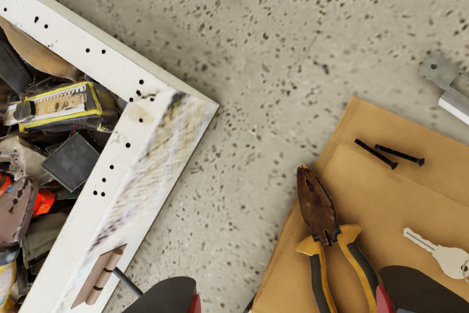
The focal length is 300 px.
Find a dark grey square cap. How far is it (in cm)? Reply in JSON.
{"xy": [64, 162], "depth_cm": 24.3}
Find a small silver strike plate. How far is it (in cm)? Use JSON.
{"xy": [467, 113], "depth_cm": 22.0}
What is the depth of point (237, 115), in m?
0.271
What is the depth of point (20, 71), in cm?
28.2
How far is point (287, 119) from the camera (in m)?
0.260
